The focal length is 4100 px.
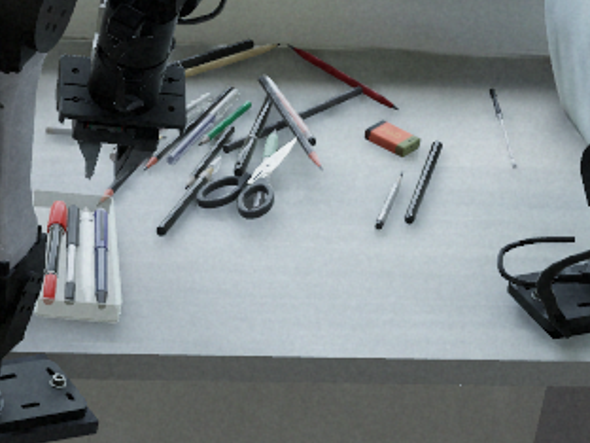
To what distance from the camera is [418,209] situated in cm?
347.6

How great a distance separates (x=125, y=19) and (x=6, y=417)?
12.46 inches

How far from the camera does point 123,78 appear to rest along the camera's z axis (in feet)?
10.445

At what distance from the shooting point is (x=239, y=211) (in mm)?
3417

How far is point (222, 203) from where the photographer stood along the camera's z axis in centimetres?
342.9

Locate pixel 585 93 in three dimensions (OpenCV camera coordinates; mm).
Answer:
(253, -111, 3575)

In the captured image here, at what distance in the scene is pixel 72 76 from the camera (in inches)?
127.30

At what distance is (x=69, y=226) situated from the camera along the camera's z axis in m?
3.353

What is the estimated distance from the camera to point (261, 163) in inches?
137.62

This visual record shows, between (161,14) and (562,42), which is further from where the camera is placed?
(562,42)

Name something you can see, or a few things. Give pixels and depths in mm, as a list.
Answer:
- orange-red eraser [401,139]: 3561 mm
- black-handled scissors [246,180]: 3454 mm
- white pen [84,218]: 3364 mm

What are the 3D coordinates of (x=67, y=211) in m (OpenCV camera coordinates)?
(-0.187, -0.009, 3.369)

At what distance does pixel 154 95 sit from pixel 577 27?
50.2cm

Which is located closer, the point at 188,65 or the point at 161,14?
the point at 161,14

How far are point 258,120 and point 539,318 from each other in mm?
349

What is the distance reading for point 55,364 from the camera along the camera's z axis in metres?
3.162

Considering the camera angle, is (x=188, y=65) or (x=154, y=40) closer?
(x=154, y=40)

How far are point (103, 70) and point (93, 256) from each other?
0.196 meters
